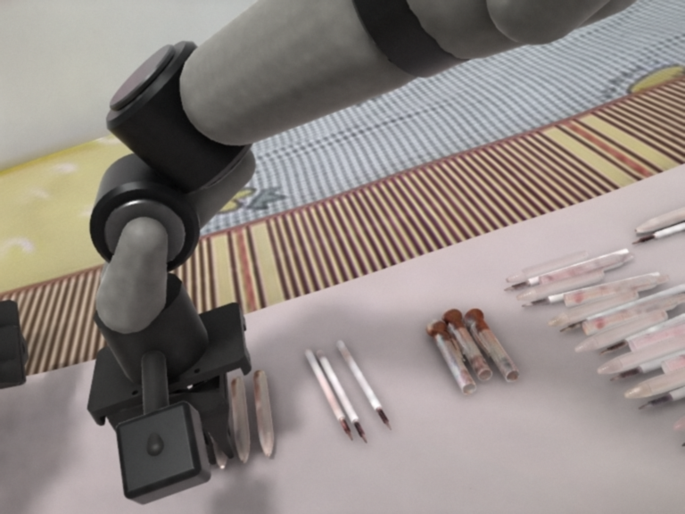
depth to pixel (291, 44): 10.2 in
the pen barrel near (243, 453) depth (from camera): 18.7 in
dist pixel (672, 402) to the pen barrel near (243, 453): 11.5 in
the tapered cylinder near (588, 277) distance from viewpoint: 21.3 in
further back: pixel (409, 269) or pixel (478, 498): pixel (409, 269)
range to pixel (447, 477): 16.9 in
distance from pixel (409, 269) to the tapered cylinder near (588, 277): 6.4 in
